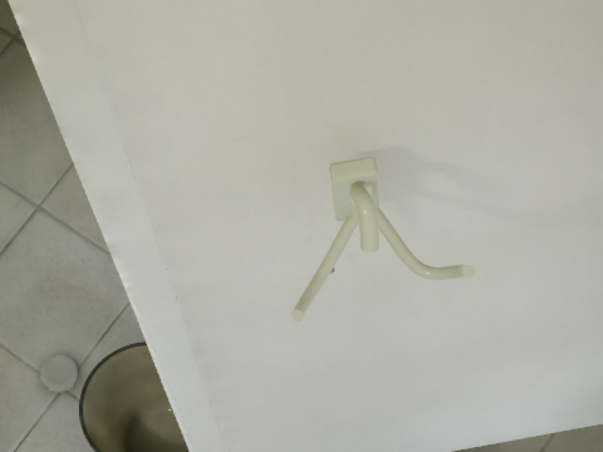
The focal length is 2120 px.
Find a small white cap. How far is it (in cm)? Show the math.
Pixel: (63, 378)
Edges: (40, 373), (79, 373)
Size in pixels = 79 − 40 = 39 px
Real size ≈ 3.0 cm
Depth = focal length × real size ÷ size in pixels = 2120 × 3.0 ÷ 39 = 163.1 cm
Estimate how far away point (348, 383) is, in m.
1.08
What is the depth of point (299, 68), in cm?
72.7
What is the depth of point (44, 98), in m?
1.73
